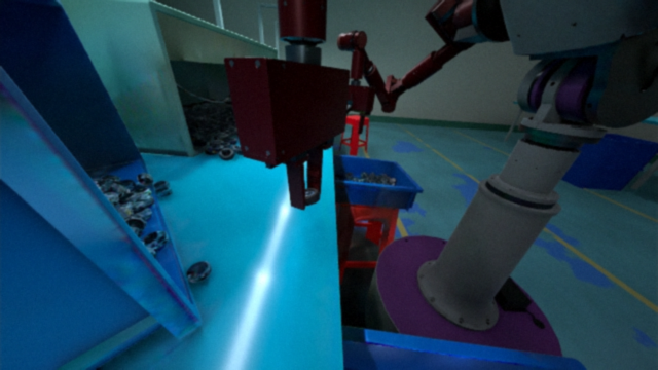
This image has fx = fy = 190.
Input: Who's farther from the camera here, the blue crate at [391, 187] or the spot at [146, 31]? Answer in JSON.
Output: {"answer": "blue crate at [391, 187]"}
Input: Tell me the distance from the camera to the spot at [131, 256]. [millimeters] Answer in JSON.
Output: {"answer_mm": 113}
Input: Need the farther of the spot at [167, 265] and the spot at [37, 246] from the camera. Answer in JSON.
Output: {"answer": "spot at [167, 265]"}
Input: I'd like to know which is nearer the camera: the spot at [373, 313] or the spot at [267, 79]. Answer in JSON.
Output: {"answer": "spot at [267, 79]"}
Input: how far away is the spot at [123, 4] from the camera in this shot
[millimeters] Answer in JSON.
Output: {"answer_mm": 345}
